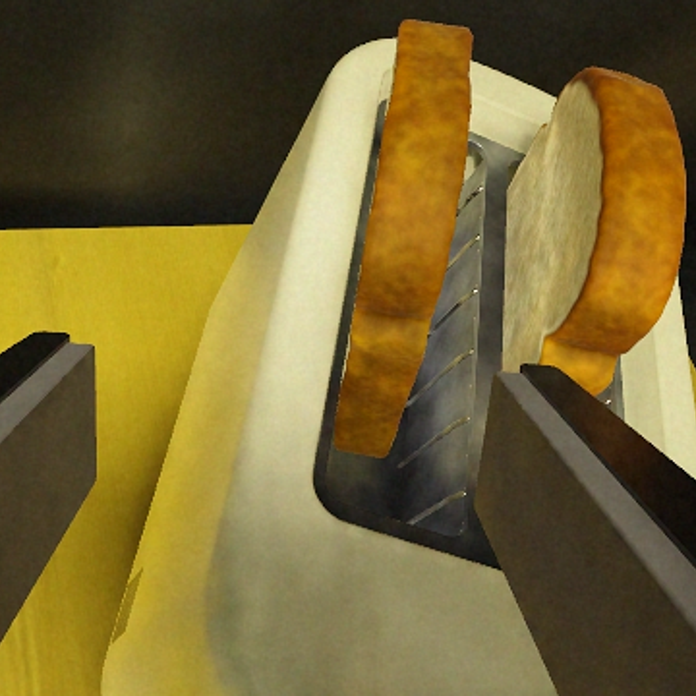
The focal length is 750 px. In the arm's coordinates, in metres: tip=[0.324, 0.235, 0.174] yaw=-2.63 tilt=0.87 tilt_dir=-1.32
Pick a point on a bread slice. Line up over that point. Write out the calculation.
Bread slice: at (405, 176)
Where the gripper would land: (87, 661)
Offset right in the picture ≈ 0.027 m
Offset up in the picture ≈ 0.069 m
Picture right, in the arm's axes = (cos(yaw), sin(yaw)) = (cos(-2.63), sin(-2.63)) = (-0.872, -0.490)
Picture up, in the arm's axes = (-sin(yaw), cos(yaw)) = (0.490, -0.872)
Move = offset right × picture right + offset up × picture up = 0.027 × (-0.872, -0.490) + 0.069 × (0.490, -0.872) = (0.010, -0.073) m
Goal = tip + move = (0.324, 0.235) + (0.010, -0.073) = (0.334, 0.162) m
Length of the move = √(0.010² + (-0.073)²) = 0.074 m
Lined up before moving (within 0.02 m)? 0.074 ≥ 0.02, so no
